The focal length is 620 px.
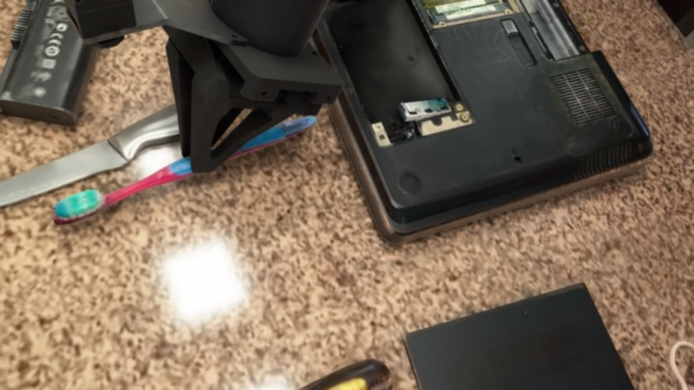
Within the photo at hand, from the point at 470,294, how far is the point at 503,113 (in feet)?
0.442

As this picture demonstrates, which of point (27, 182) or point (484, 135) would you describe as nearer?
point (27, 182)

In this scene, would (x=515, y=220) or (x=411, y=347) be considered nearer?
(x=411, y=347)

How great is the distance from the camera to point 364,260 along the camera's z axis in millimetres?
419

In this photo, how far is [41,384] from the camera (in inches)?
13.65

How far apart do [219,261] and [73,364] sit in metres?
0.102

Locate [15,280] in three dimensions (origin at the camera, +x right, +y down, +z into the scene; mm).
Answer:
(-195, 50, 367)

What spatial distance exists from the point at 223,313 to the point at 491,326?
0.175m

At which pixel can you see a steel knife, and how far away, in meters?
(76, 166), 0.400 meters

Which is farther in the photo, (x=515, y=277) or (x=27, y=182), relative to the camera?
(x=515, y=277)

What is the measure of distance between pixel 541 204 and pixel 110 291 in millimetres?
308

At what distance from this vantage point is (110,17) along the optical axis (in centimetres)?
27.8

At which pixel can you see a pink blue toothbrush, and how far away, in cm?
(95,200), 36.5 cm

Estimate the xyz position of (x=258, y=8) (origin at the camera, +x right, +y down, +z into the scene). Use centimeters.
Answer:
(-4.4, -9.4, 31.3)

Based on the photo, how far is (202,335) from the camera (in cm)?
37.6

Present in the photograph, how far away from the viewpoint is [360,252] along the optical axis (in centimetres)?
42.1

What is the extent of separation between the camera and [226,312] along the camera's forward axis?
1.264 feet

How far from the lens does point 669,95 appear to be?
0.547 m

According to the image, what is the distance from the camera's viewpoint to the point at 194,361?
1.211ft
